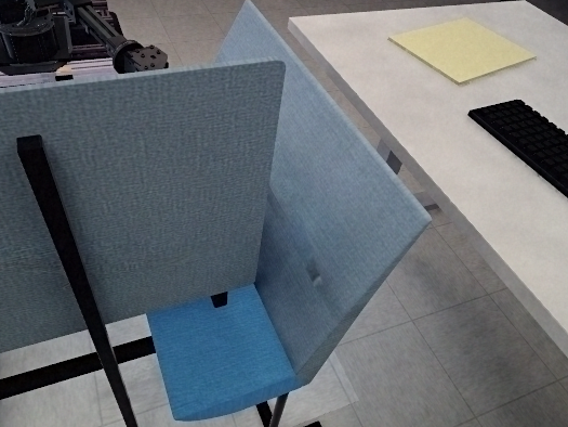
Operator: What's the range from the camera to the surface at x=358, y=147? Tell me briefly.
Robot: Close to 620 millimetres.
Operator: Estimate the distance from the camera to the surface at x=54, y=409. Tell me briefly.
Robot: Depth: 1072 millimetres.
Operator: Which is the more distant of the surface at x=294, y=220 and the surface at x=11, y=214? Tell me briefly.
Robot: The surface at x=294, y=220, I'd say.
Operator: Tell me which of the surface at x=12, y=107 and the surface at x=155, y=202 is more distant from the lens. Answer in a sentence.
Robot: I'd go with the surface at x=155, y=202.
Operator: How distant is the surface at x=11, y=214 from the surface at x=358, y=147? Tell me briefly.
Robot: 428 millimetres or so.
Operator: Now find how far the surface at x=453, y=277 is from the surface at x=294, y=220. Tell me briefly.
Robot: Somewhere around 994 millimetres.
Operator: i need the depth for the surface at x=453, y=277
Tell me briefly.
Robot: Estimated at 1524 millimetres.
